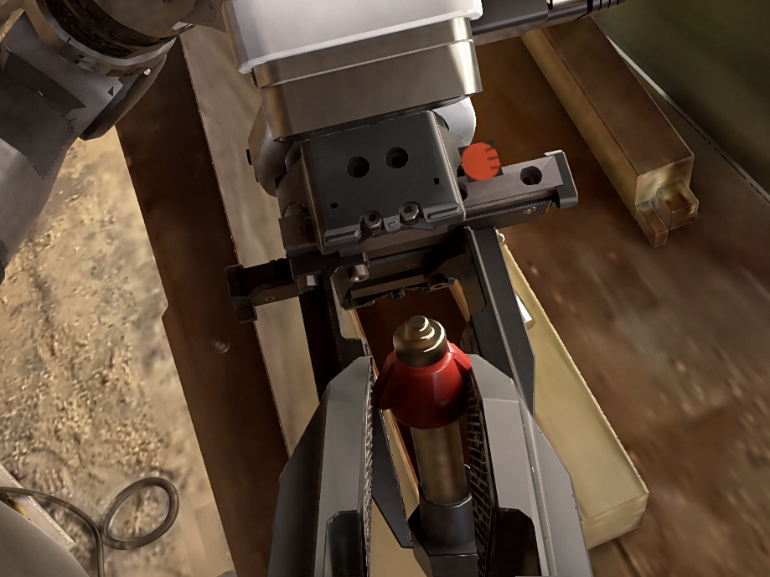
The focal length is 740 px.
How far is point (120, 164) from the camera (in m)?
1.88
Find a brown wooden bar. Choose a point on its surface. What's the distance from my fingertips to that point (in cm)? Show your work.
Where the fingertips would meet: pixel (424, 362), depth ≈ 16.7 cm
Brown wooden bar: pixel (621, 115), depth ≈ 43.5 cm
Forward = object depth - fingertip depth = 43.5 - 16.7 = 26.8 cm
Right of the fingertips ≈ 12.8 cm
Down from the fingertips ≈ -13.1 cm
Distance = √(forward² + right² + down²) = √(26.8² + 12.8² + (-13.1)²) = 32.5 cm
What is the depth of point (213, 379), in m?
0.46
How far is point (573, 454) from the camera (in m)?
0.32
